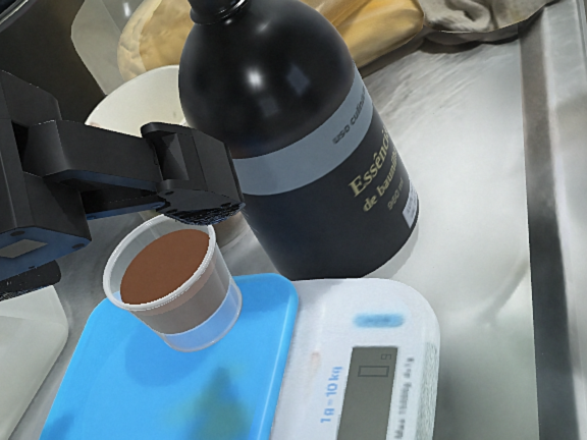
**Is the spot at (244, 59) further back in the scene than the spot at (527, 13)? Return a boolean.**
False

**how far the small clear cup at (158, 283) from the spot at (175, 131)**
14.8 centimeters

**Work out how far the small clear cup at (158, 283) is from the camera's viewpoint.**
45.4 centimeters

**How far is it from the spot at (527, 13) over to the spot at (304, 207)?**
25.0 centimeters

